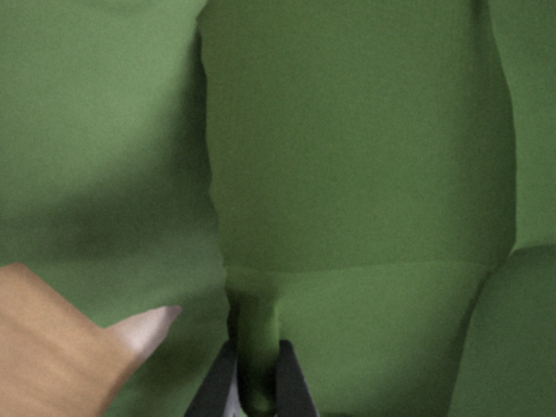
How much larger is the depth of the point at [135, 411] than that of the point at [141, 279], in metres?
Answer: 0.038 m
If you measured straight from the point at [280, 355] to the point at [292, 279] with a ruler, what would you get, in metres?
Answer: 0.016 m
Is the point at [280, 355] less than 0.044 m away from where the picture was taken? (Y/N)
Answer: N
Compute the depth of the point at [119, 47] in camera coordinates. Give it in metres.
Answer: 0.079 m
